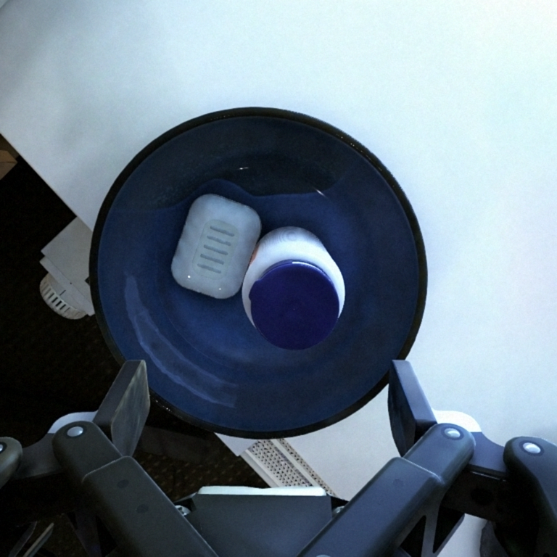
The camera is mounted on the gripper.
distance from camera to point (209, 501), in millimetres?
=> 110 millimetres
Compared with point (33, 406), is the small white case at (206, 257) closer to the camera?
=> yes
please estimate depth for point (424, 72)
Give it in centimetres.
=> 30.6 centimetres
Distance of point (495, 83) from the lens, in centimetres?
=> 30.6 centimetres
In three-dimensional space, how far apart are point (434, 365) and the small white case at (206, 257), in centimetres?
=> 17.7 centimetres
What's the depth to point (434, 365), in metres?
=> 0.340 metres
